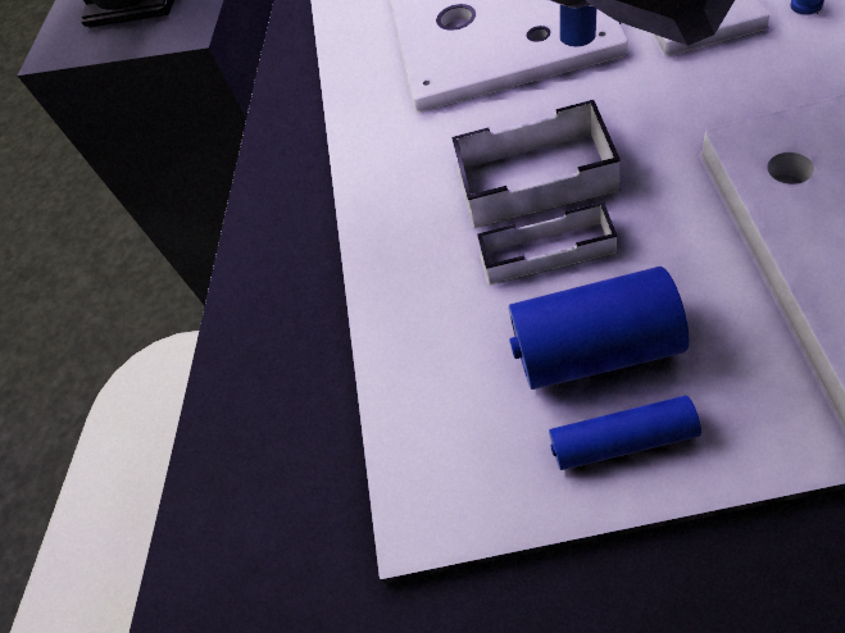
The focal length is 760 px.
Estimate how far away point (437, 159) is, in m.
0.370
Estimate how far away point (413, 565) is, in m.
0.265
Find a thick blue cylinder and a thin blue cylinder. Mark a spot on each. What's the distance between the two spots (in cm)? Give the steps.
Thick blue cylinder: pixel (553, 350), depth ≈ 26.8 cm
Thin blue cylinder: pixel (680, 418), depth ≈ 25.9 cm
Gap across the image ≈ 4.7 cm
Depth gap = 26.8 - 25.9 = 0.9 cm
Total distance = √(gap across the image² + depth gap²) = √(4.7² + 0.9²) = 4.8 cm
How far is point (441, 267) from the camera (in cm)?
33.4
